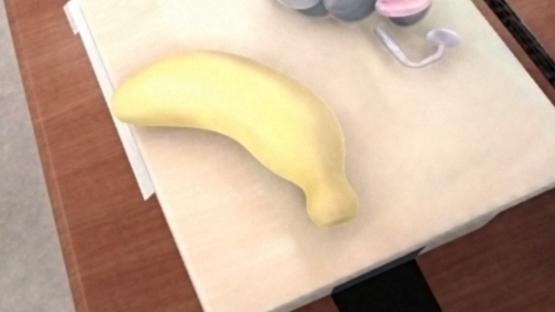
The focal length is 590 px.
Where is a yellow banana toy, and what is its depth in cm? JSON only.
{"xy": [198, 86], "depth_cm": 20.4}
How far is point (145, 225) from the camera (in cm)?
31.4
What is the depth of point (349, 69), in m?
0.233
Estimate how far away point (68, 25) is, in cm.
38.2
